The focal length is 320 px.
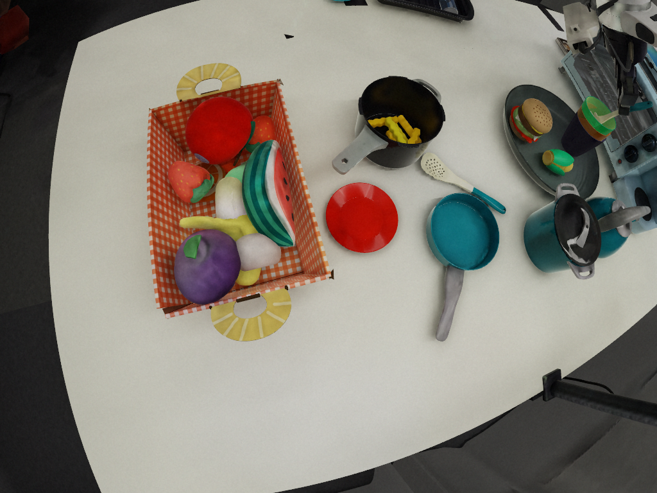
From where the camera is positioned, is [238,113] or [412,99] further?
[412,99]

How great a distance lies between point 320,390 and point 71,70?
77.2 centimetres

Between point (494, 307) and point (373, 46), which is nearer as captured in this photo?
point (494, 307)

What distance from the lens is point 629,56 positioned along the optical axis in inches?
9.52

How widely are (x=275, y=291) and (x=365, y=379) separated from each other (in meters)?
0.18

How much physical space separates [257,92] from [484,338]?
45.9 centimetres

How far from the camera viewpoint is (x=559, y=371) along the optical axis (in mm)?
411

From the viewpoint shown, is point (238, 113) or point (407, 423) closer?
point (238, 113)

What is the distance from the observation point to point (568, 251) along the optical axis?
37.1 cm

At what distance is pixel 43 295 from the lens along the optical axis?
1054 mm

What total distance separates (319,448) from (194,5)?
33.07 inches

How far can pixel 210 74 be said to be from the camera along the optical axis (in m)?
0.35

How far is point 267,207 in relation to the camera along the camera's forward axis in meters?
0.33

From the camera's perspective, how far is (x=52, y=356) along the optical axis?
100.1 centimetres

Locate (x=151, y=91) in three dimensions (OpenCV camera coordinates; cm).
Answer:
(-30.8, -26.9, 46.1)

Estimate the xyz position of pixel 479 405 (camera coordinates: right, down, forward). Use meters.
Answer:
(0.219, 0.230, 0.397)

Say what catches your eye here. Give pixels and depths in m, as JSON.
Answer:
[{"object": "teal frying pan", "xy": [464, 246], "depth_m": 0.447}, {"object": "round red plush toy", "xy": [216, 133], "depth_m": 0.335}, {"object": "black pot", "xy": [426, 118], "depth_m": 0.442}, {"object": "plush watermelon slice", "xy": [267, 171], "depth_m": 0.340}, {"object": "dark pot lid", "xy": [575, 241], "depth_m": 0.372}, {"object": "red saucer", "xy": [365, 228], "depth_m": 0.437}]

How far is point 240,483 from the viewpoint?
0.34m
